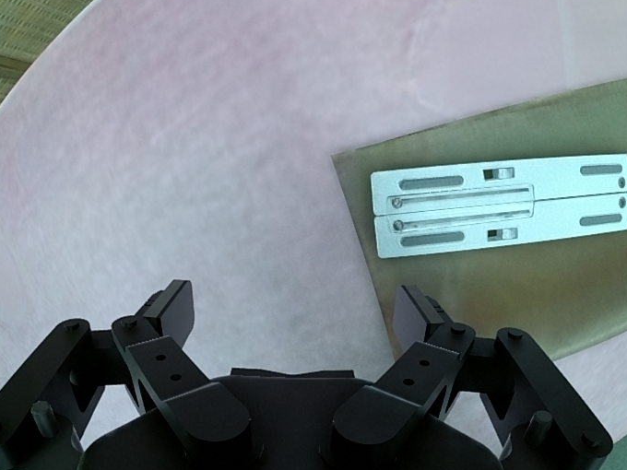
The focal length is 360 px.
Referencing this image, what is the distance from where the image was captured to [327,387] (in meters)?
0.079

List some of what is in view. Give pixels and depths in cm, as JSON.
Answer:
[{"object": "white folded laptop stand", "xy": [515, 209], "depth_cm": 23.1}]

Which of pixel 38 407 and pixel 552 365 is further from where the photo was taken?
pixel 552 365

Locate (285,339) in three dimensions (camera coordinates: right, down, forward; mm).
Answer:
(-23, 88, 294)

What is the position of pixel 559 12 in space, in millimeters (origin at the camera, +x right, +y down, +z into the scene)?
(206, -183, 212)

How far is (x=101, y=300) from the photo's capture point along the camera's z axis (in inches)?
12.41

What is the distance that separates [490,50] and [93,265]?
399mm

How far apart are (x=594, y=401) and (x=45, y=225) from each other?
1.983ft

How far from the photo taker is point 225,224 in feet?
0.925

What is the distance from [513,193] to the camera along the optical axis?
229 millimetres

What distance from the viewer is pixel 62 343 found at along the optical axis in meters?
0.082

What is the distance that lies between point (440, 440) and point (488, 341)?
55mm

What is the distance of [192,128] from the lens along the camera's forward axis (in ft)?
0.889

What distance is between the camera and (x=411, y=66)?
24.1cm

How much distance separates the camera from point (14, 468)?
1.77 inches

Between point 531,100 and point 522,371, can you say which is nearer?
point 522,371

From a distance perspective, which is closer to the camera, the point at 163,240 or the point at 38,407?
the point at 38,407

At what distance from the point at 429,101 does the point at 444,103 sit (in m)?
0.012
